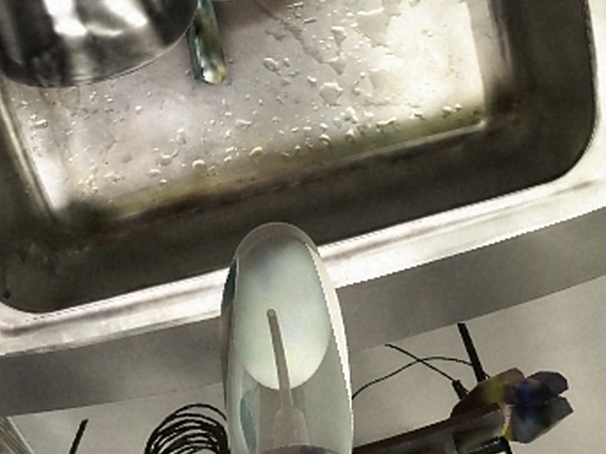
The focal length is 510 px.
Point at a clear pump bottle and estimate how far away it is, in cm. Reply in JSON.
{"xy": [288, 382], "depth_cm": 11.6}
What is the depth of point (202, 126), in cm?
42.5
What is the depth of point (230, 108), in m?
0.420
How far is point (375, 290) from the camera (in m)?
0.341
